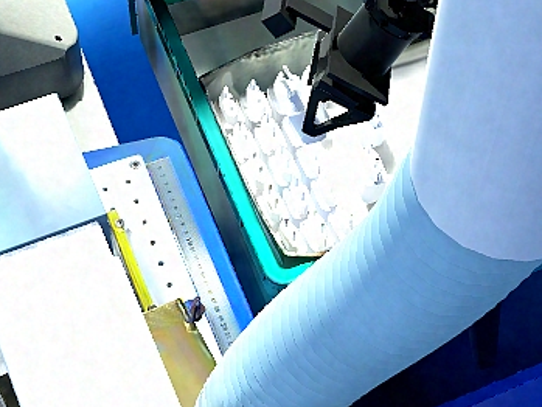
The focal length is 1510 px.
Between pixel (452, 120) and the yellow bar at pixel (134, 267), the object deeper in the scene is the yellow bar at pixel (134, 267).
Comparing how far pixel (491, 39) and the metal ruler strip at pixel (218, 299) are from the camera, the farther is the metal ruler strip at pixel (218, 299).
With pixel (514, 168) set to zero depth, pixel (326, 53) sits at 80.4 cm.
The scene depth at pixel (142, 193) is 155.2 cm.
A string stretched from the metal ruler strip at pixel (218, 299) to the yellow bar at pixel (134, 267) would measure 8.9 cm.
The distance separating pixel (514, 168) and pixel (326, 53) is roughly 81.5 cm.
The picture puts pixel (448, 114) at a depth of 63.1 cm.
The depth of pixel (485, 249) is 69.4 cm.
